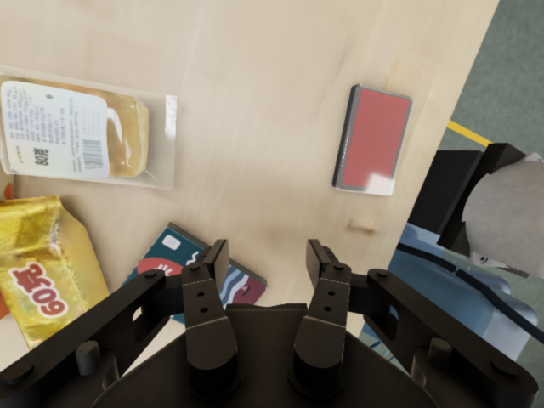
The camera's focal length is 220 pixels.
<question>depth of the packaged cake at 91,143
A rough figure will do. Say it as you would aloud.</question>
<answer>Eighteen centimetres</answer>
<question>Need depth of the surface at 280,69 from the camera. A rough figure will do. Say it as you would aloud.</question>
<answer>Twenty-four centimetres</answer>
<question>the depth at the surface at 510,227? A rough figure will do. Say it as you would aloud.</question>
<answer>Twenty-nine centimetres</answer>
<question>Which one is less deep in the scene, the surface at 29,142 or the surface at 246,69?</question>
<answer>The surface at 29,142</answer>
<question>how far behind the surface at 387,44, depth-wise, is the surface at 444,117? A rough figure will do. Say it as you would aloud.</question>
<answer>Four centimetres</answer>
<question>Is the surface at 205,182 at less than 50 centimetres from the camera? (Y/N)</question>
<answer>Y</answer>
